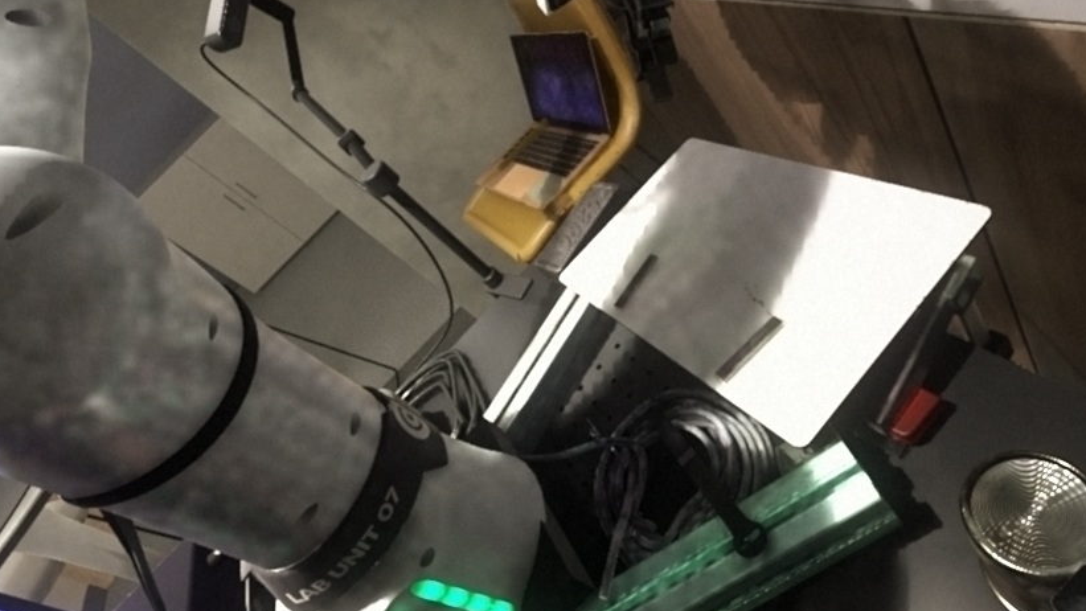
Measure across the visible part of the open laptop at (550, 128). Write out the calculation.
Real size: about 34.5 cm
Endpoints: (532, 207), (573, 31)
Size in pixels = sqrt((573 - 532)^2 + (207 - 31)^2) = 181 px
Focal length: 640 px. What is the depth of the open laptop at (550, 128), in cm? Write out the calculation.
Depth = focal length * real size / size in pixels = 640 * 34.5 / 181 = 122.0 cm
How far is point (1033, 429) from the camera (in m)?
0.365
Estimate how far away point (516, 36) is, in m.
1.395
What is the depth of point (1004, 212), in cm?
89.8
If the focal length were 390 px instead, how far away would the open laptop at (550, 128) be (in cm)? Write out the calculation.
Depth = focal length * real size / size in pixels = 390 * 34.5 / 181 = 74.3 cm
